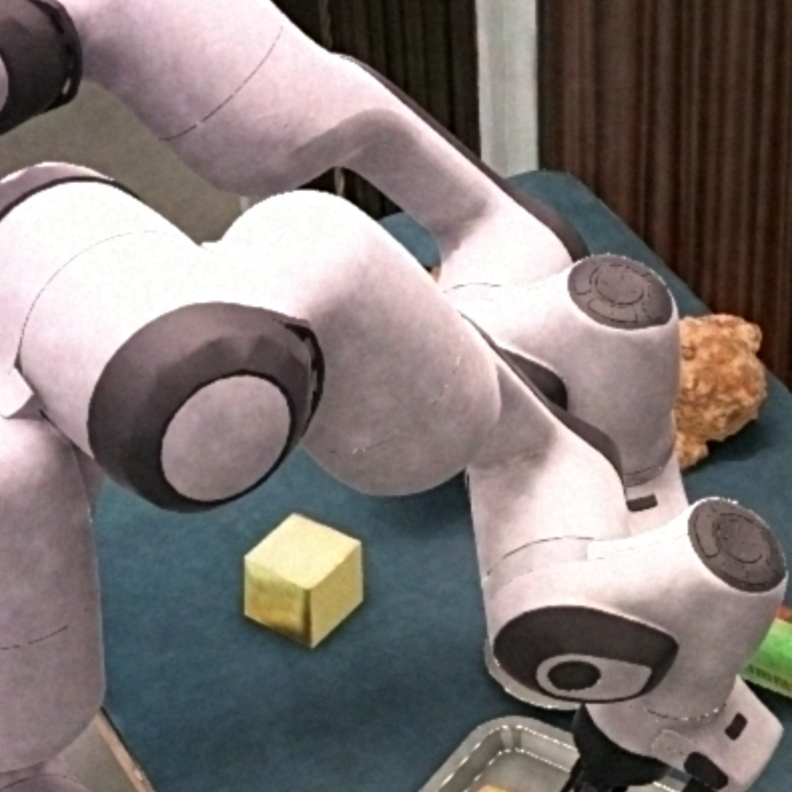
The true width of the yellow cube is ten centimetres.
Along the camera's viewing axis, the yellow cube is two hundred one centimetres out.
